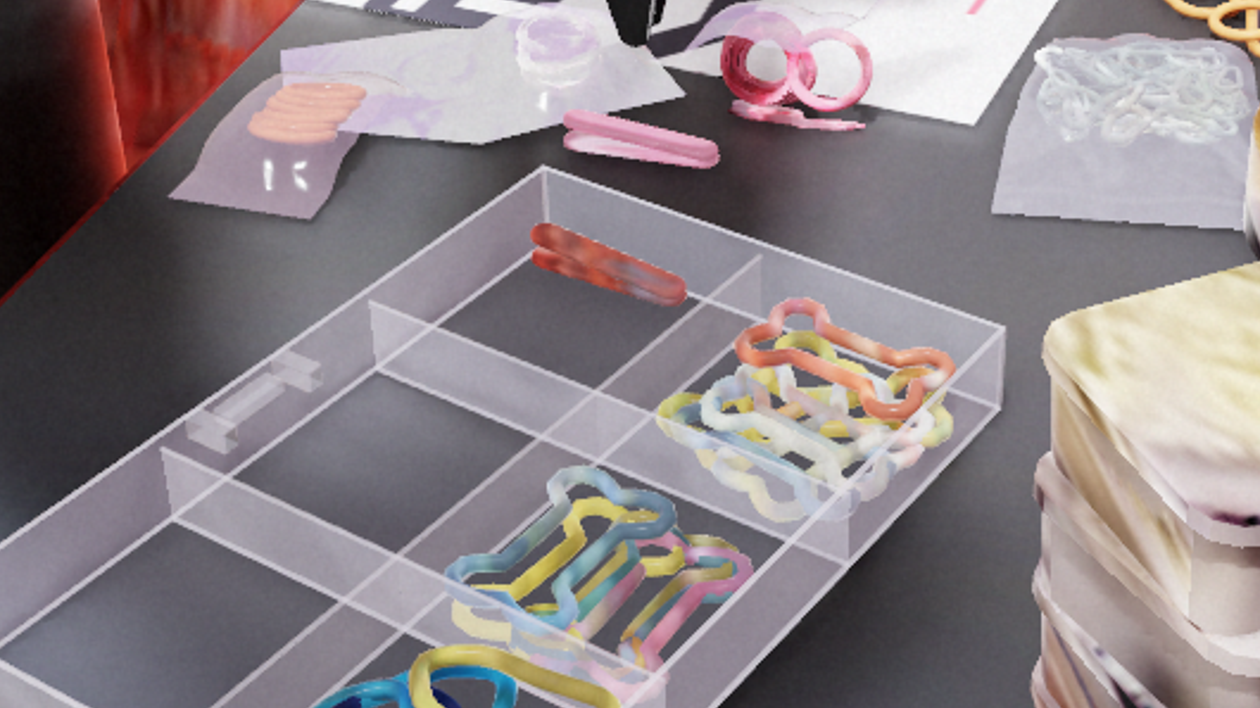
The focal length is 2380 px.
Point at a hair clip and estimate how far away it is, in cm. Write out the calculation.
Pixel: (609, 129)
Endpoints: (573, 129), (717, 149)
Apparent span = sqrt((717 - 573)^2 + (149 - 129)^2) = 145 px
Real span ≈ 4.1 cm
Depth = focal length * real span / apparent span = 2380 * 4.1 / 145 = 67.3 cm
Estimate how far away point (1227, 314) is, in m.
0.36
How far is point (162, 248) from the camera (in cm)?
62.3
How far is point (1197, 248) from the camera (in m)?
0.62
